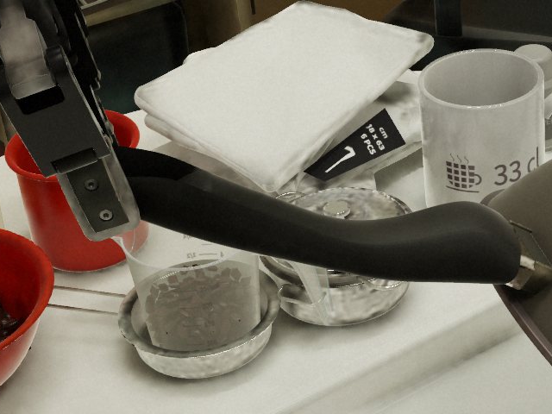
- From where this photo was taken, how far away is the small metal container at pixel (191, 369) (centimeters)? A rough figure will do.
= 92
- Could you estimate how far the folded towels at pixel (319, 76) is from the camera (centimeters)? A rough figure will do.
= 108
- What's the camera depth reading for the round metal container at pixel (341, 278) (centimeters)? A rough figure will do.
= 92
